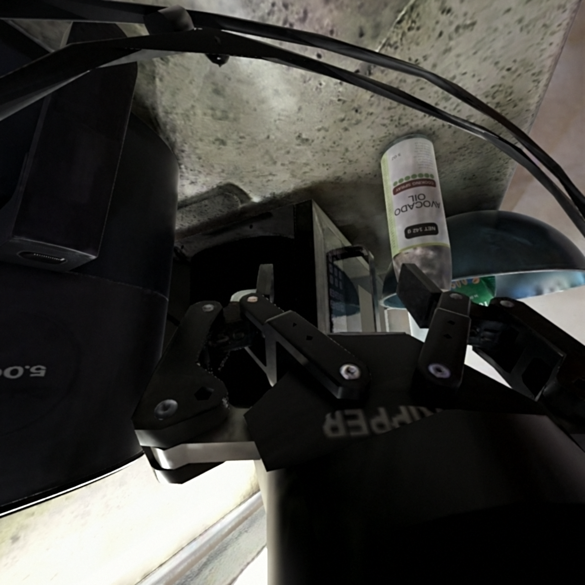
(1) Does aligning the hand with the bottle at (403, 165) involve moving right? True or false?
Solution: true
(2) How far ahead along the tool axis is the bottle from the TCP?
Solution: 13.3 cm
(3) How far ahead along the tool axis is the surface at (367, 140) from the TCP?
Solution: 16.1 cm
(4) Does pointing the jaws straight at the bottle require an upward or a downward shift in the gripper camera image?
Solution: up
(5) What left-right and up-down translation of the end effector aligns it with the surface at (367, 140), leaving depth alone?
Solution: right 5.5 cm, up 7.2 cm
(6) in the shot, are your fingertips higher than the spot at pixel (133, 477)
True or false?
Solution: true
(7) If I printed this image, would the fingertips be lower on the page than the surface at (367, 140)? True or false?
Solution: true
